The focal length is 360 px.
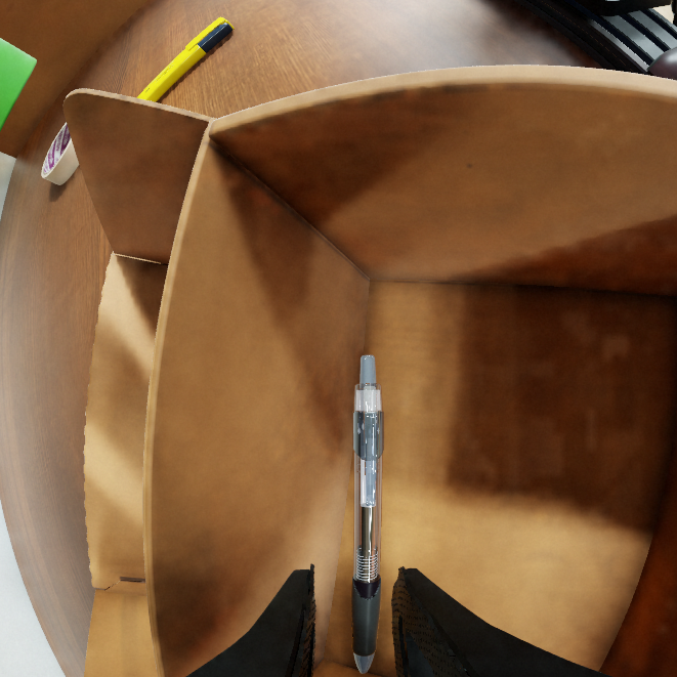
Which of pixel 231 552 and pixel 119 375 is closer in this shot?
pixel 231 552

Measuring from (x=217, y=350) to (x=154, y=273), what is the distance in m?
0.131

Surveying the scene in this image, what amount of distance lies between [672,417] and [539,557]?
0.238 feet

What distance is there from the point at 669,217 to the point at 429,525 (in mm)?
126

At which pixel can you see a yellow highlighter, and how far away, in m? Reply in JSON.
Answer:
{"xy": [174, 71], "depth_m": 0.232}

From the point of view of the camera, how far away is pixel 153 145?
69 millimetres

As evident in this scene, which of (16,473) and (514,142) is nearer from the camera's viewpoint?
(514,142)

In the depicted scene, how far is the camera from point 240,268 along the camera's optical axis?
0.072 m

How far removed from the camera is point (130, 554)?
0.154 m

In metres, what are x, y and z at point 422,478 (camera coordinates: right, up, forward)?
(0.032, -0.053, 0.127)

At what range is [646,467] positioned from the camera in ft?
0.308

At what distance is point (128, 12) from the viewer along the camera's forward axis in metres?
0.386

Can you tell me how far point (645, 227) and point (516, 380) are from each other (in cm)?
7.2

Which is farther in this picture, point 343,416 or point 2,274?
point 2,274

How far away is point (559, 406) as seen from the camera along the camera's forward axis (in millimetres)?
112

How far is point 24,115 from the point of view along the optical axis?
0.439 meters

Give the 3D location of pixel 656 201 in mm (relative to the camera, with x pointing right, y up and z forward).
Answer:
(65, 28, 50)

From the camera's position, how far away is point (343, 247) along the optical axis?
113 millimetres
